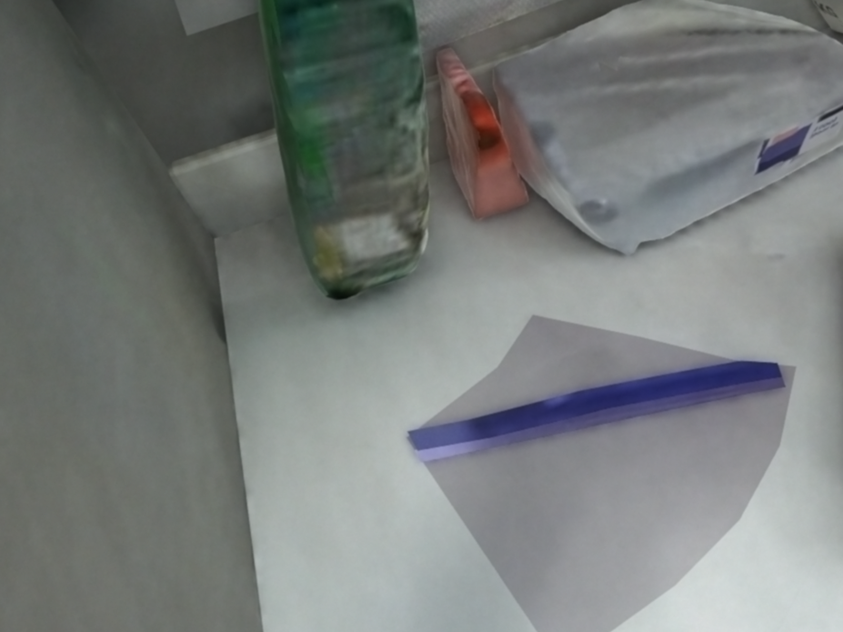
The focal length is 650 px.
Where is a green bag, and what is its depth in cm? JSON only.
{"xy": [327, 24], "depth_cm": 44.6}
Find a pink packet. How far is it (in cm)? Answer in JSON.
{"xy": [460, 98], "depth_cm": 54.2}
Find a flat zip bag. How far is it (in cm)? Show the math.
Pixel: (585, 511)
Edges: (476, 542), (731, 359)
Size in the image = √((731 − 476)² + (542 − 359)²) = 314 px
Real size ≈ 23.1 cm
Depth = focal length × real size / size in the image = 650 × 23.1 / 314 = 47.8 cm
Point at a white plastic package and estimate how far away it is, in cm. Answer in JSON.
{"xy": [773, 95], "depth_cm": 50.8}
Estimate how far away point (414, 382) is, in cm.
52.3
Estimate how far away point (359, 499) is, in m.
0.468
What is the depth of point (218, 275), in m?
0.632
